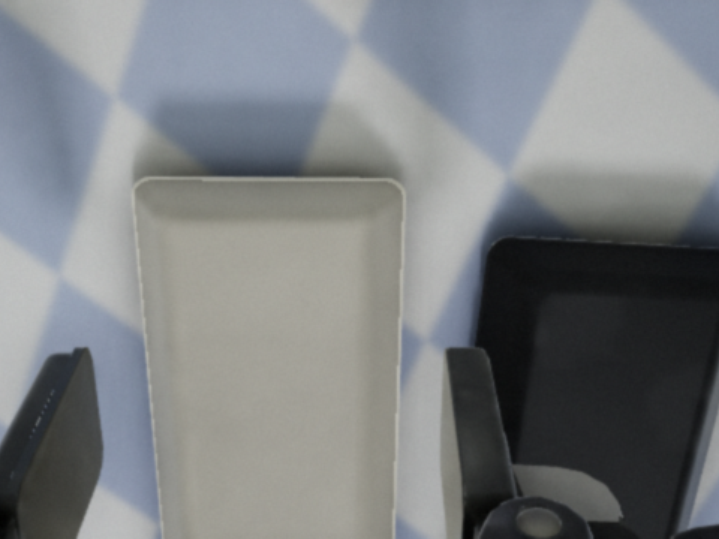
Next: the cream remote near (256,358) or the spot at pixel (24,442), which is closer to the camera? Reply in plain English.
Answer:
Between the cream remote near (256,358) and the spot at pixel (24,442), the one closer to the camera is the spot at pixel (24,442).
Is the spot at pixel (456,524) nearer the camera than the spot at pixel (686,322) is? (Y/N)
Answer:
Y.
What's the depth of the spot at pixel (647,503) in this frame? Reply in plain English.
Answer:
The distance from the camera to the spot at pixel (647,503) comes out to 0.182 meters.
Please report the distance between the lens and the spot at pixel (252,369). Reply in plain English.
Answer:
The depth of the spot at pixel (252,369) is 0.169 meters.
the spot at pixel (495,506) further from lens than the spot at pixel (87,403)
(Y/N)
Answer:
N.
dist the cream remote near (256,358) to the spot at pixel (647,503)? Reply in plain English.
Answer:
The Euclidean distance from the cream remote near (256,358) to the spot at pixel (647,503) measures 0.073 meters.
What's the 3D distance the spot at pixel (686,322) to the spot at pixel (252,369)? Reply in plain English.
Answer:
A straight line from the spot at pixel (686,322) to the spot at pixel (252,369) would be 0.070 meters long.
